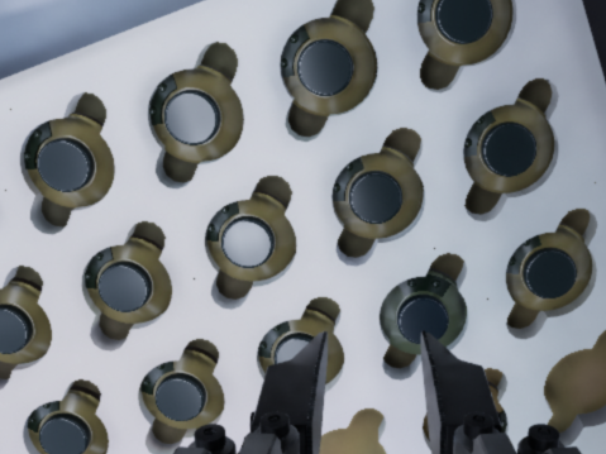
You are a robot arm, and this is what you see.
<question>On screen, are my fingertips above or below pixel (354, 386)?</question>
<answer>In the frame, the fingertips are above pixel (354, 386).</answer>
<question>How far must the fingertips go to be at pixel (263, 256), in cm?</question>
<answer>I estimate 5 cm.</answer>
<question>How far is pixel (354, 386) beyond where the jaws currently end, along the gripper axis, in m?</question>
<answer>That'd be 0.03 m.</answer>
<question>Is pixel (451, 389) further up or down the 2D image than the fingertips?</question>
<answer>Pixel (451, 389) is further down in the 2D image.</answer>
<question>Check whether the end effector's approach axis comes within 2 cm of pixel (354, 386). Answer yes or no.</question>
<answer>no</answer>
